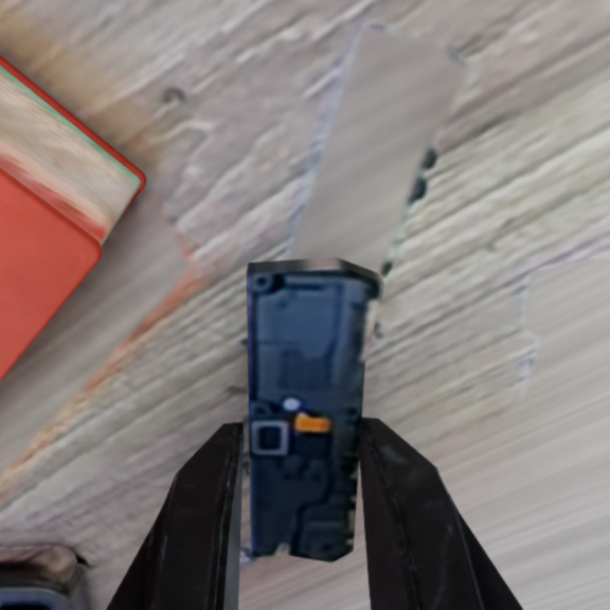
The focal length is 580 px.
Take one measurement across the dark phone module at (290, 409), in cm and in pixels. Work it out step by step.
Physical size ≈ 1.9 cm
Endpoints: (248, 409), (362, 409)
Apparent size = 362 − 248 = 114 px
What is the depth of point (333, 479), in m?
0.107
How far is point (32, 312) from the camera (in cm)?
9.4
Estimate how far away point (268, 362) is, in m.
0.095
